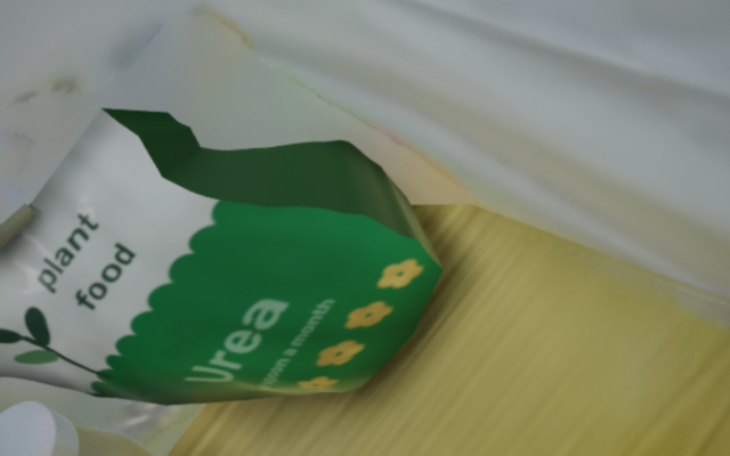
Quick one: depth of the spot at pixel (177,279)? Reply in plain English. -> It's about 642 mm away.
Let me know the depth of the spot at pixel (53,210). Reply in plain English. -> I'd say 635 mm.
From the viewpoint of this shot, is the spot at pixel (337,221) under 440 mm away? Return a boolean. -> False
